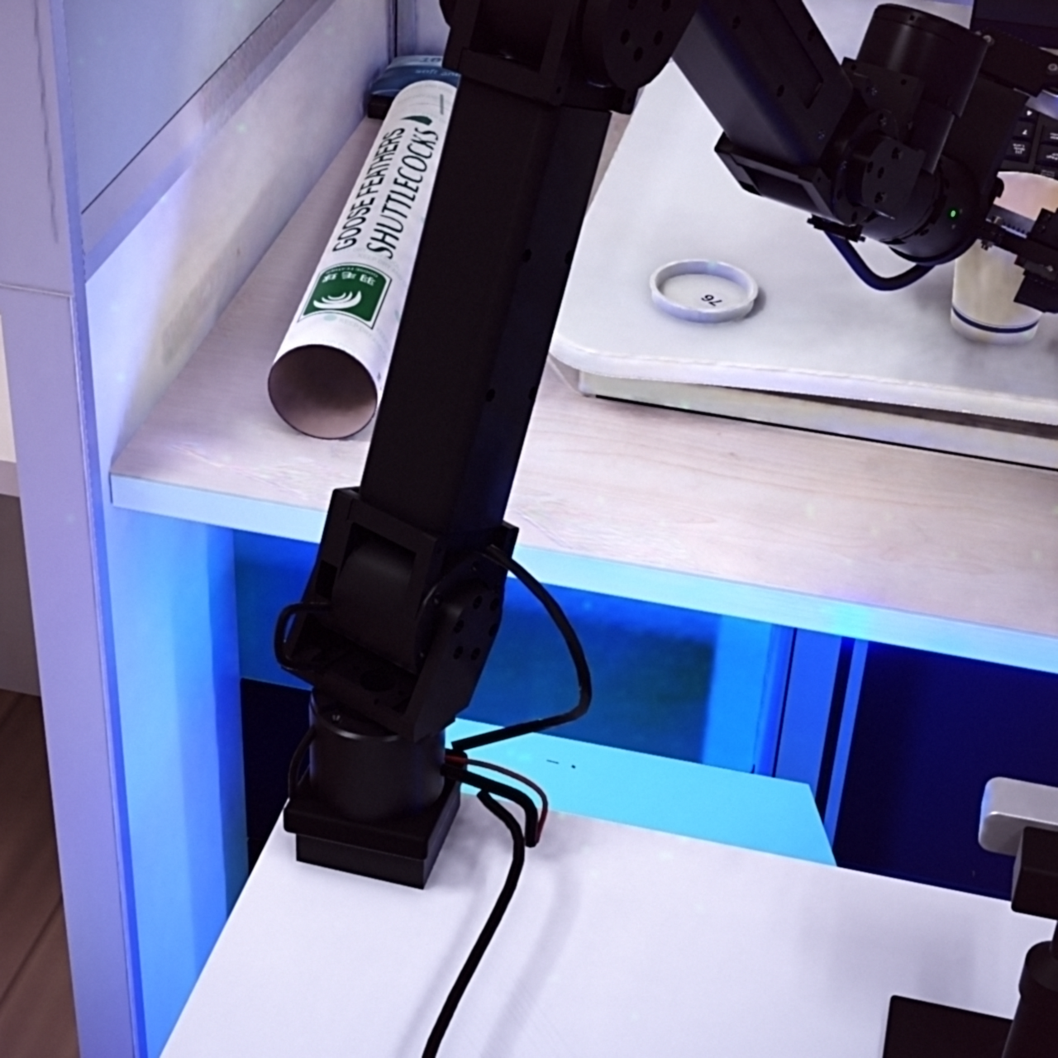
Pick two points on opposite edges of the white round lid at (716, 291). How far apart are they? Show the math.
Real span ≈ 6.6 cm
Edge pixels: (650, 286), (756, 295)
Span in the image = sqrt((756 - 650)^2 + (295 - 286)^2) = 106 px
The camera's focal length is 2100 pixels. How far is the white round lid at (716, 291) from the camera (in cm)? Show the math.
Depth = focal length * real span / span in the image = 2100 * 6.6 / 106 = 130.8 cm
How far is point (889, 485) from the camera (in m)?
1.245
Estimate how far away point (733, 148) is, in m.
1.037
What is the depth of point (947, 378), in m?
1.241
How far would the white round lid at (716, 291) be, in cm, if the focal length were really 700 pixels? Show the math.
Depth = focal length * real span / span in the image = 700 * 6.6 / 106 = 43.6 cm
